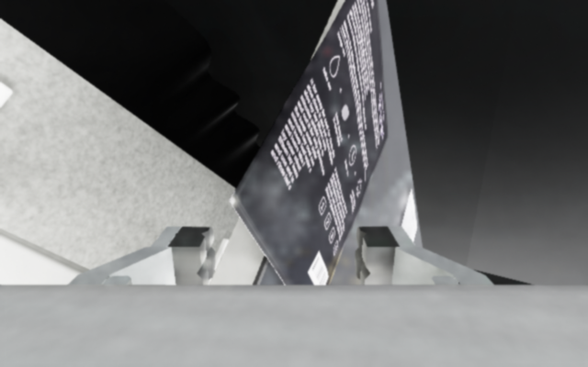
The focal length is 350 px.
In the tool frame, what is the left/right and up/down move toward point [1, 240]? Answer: 33.0 centimeters to the left and 12.8 centimeters down
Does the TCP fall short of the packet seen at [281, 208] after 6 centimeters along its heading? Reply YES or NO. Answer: NO
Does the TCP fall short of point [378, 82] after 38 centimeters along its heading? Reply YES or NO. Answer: NO
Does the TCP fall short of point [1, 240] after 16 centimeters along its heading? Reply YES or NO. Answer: YES
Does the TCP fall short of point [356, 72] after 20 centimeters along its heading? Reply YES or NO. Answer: NO
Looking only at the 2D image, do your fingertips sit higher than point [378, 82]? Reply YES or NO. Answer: NO
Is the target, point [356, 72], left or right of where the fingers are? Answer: right
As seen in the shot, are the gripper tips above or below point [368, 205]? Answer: below
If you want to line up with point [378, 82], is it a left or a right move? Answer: right
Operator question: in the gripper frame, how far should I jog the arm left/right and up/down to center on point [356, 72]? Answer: 4.2 centimeters to the right and 5.6 centimeters up
